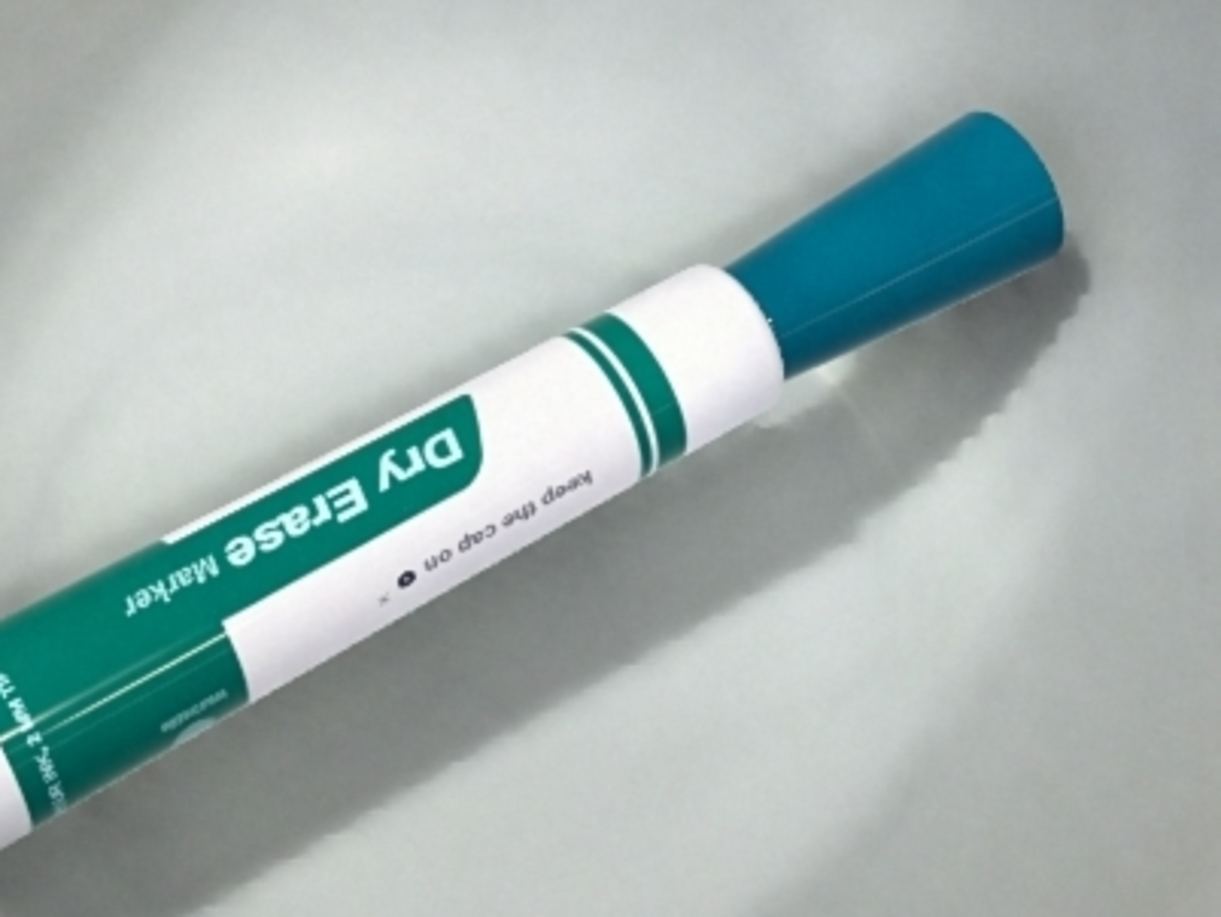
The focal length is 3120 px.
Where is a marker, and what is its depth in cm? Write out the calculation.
Pixel: (101, 687)
Edges: (292, 471), (374, 631)
Size in pixels = sqrt((374 - 292)^2 + (631 - 471)^2) = 180 px
Real size ≈ 1.7 cm
Depth = focal length * real size / size in pixels = 3120 * 1.7 / 180 = 29.5 cm
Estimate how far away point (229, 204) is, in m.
0.352
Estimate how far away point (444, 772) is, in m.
0.317
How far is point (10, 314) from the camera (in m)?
0.340
